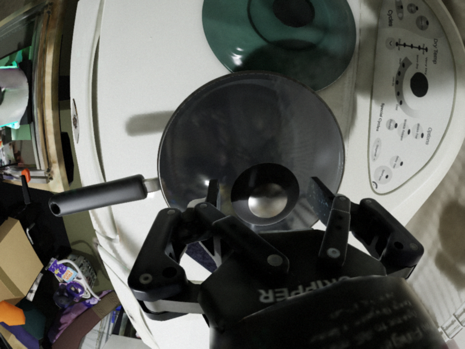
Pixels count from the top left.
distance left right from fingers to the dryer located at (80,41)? left: 30.7 cm
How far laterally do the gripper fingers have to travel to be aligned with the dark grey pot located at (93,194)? left: 17.6 cm
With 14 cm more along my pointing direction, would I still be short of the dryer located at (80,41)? yes
